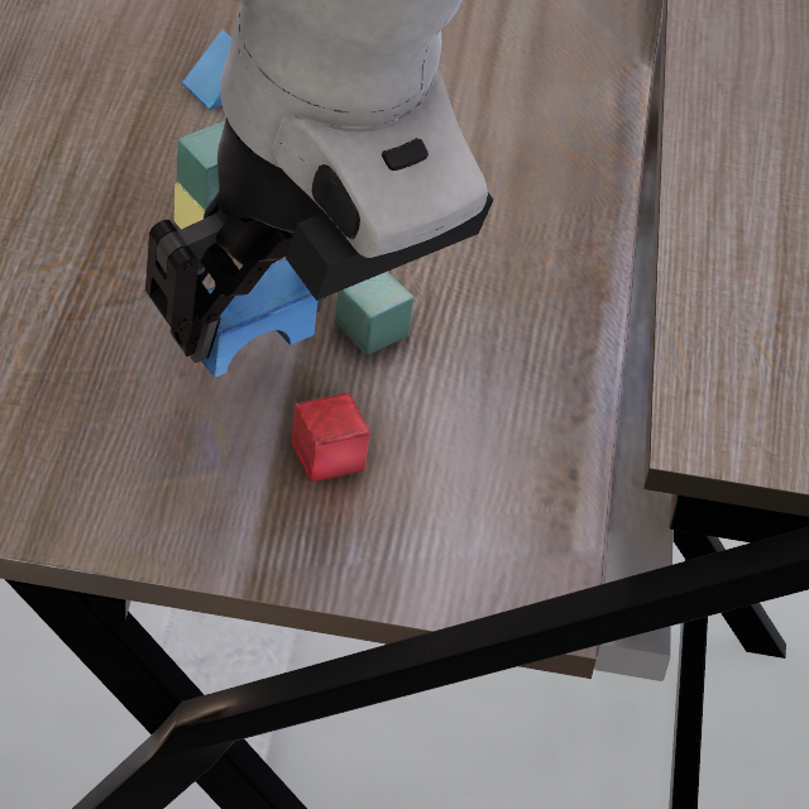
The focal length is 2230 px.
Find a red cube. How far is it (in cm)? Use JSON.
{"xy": [326, 427], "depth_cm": 109.4}
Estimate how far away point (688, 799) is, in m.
1.724
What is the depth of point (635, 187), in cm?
129.2
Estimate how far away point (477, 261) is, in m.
1.235
